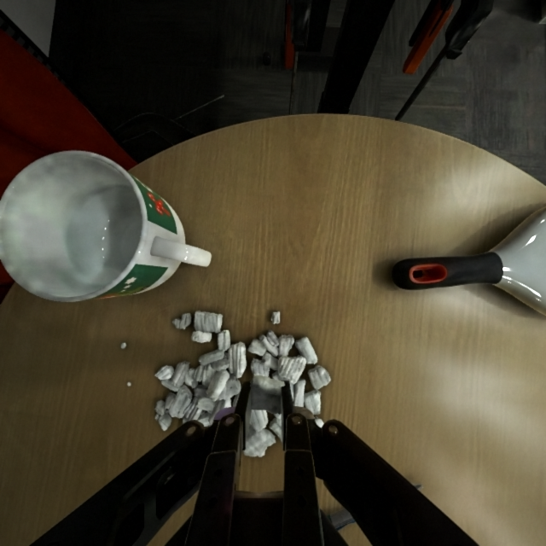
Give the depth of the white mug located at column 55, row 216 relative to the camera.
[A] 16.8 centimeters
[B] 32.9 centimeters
A
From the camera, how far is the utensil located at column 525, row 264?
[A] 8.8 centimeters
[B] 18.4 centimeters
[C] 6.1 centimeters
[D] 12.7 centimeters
B
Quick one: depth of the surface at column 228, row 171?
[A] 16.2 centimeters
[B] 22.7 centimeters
B
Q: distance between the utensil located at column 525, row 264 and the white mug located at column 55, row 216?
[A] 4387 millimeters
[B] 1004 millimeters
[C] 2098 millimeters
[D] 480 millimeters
D
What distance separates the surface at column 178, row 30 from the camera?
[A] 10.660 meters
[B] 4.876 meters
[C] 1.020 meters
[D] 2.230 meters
C
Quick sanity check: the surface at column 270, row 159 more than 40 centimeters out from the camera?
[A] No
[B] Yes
A
